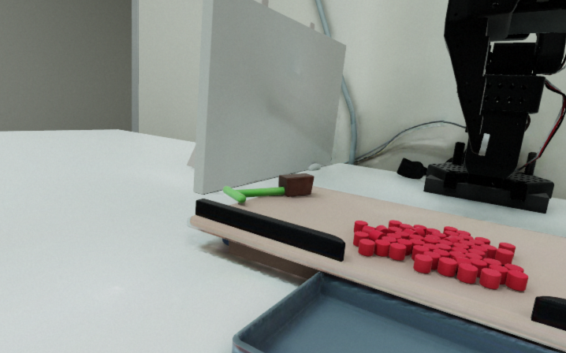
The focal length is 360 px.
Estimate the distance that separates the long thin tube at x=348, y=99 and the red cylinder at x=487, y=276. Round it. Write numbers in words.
sixteen inches
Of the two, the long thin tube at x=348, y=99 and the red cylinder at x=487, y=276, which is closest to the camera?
the red cylinder
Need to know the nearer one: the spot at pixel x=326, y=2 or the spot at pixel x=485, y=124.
the spot at pixel x=485, y=124
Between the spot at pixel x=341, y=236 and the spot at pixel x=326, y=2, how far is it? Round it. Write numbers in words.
eighteen inches
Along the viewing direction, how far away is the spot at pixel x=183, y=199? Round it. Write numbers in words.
ten inches
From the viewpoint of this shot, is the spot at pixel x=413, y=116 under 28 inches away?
yep
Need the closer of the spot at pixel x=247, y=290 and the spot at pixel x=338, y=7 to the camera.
the spot at pixel x=247, y=290
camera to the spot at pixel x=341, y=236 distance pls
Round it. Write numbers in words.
six inches
